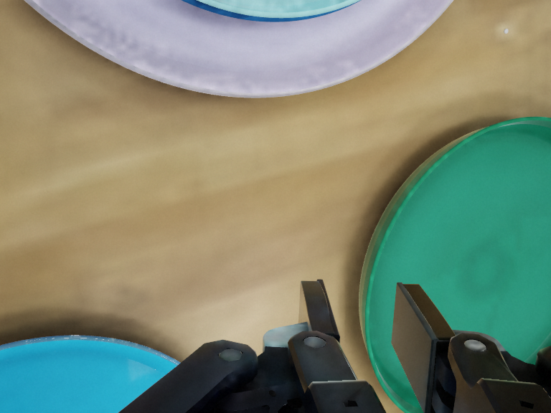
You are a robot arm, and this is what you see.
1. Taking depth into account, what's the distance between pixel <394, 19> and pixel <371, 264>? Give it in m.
around 0.117 m
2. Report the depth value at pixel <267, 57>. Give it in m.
around 0.232 m
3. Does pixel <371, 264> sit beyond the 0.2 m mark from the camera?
yes
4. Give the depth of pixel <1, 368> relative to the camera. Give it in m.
around 0.223 m
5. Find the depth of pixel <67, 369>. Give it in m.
around 0.234 m
